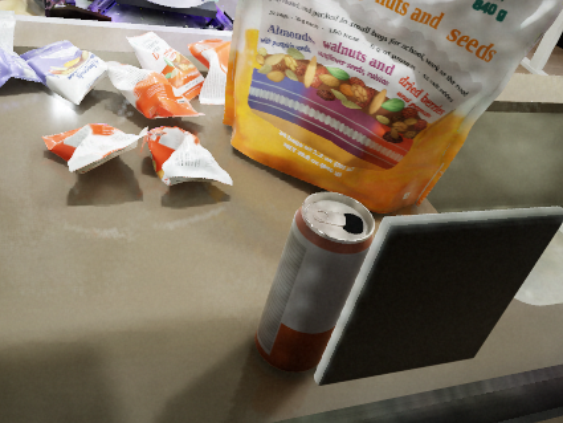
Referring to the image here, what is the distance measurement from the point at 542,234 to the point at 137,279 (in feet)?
1.148

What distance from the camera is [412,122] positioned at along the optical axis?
665 mm

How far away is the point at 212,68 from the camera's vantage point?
81.0 centimetres

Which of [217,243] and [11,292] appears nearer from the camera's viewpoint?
[11,292]

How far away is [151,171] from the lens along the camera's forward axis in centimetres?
67.5

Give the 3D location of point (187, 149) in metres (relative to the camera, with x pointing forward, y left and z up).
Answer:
(0.641, 0.090, 0.060)

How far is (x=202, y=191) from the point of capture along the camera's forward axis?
67.0 centimetres

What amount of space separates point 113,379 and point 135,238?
15.5cm

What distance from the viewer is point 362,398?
51.3cm

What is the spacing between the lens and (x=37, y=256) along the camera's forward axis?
21.47 inches

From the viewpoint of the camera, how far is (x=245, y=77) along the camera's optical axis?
71.1 centimetres

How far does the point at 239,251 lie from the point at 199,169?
92 millimetres

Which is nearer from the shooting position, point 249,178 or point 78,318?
point 78,318

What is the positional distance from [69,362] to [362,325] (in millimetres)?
265

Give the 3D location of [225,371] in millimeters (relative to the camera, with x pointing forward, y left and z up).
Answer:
(501, 42, -121)

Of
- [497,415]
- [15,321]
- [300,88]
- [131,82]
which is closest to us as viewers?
[497,415]

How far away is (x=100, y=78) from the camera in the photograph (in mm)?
740
